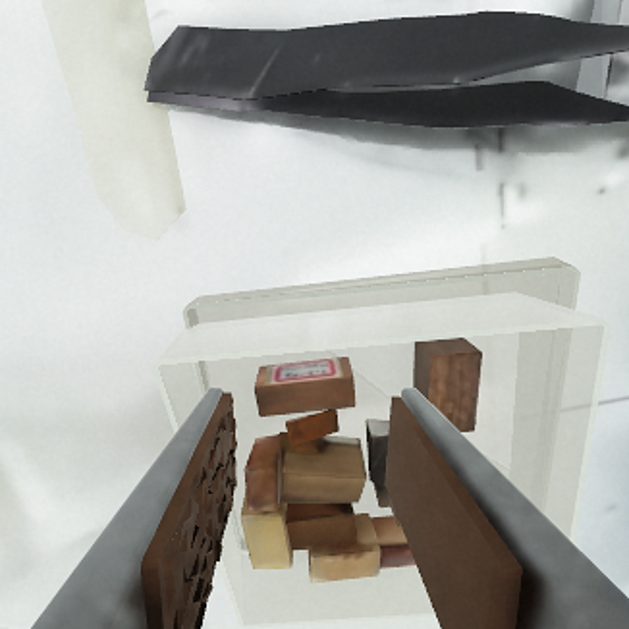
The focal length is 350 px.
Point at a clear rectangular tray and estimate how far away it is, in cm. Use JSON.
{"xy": [271, 301], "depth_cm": 12.4}
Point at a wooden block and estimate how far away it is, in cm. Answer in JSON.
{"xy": [357, 566], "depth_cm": 14.1}
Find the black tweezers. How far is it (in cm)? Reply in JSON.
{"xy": [215, 80], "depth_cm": 9.9}
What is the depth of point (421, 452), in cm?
6.4
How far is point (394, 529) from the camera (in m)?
0.15
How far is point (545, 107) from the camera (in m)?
0.09
